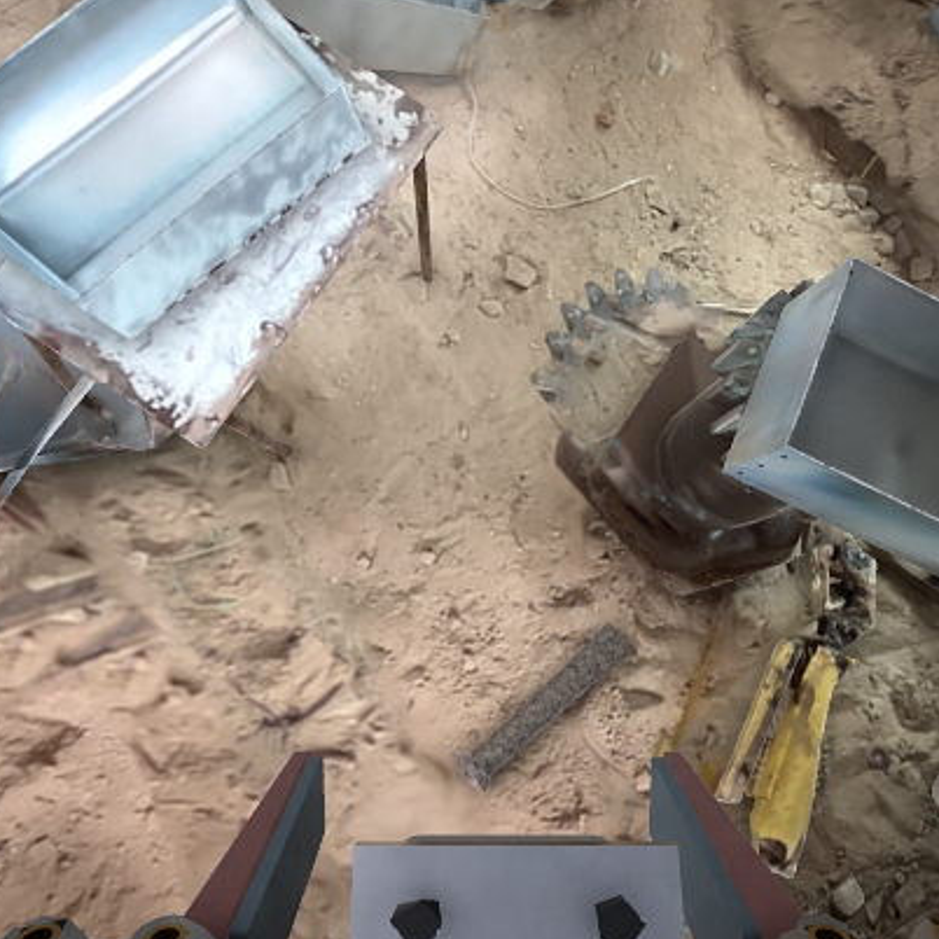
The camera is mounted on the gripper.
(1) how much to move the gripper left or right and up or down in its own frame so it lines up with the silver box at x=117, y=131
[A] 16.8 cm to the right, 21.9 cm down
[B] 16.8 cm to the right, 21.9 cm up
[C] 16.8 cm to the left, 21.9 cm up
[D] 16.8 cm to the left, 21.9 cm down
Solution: C
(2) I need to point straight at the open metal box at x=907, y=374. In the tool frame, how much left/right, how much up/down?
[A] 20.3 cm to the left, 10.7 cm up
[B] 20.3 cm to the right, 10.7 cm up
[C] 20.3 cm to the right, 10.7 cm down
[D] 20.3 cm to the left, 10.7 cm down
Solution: B
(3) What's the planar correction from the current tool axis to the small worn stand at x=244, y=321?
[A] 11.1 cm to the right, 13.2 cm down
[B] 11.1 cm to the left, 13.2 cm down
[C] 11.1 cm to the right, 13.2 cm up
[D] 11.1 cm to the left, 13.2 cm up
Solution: D
